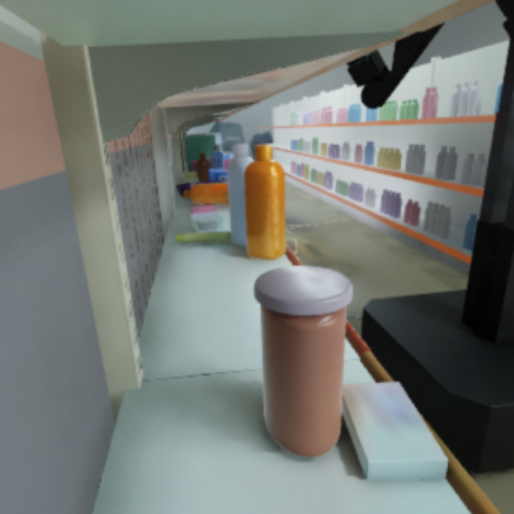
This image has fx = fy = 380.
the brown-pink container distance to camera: 11.4 inches
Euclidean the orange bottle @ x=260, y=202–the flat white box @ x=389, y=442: 20.9 inches
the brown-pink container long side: 6.4 inches
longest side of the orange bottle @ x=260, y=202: 8.0 inches
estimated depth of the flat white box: 12.2 inches
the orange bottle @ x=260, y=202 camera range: 30.2 inches
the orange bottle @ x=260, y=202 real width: 3.2 inches
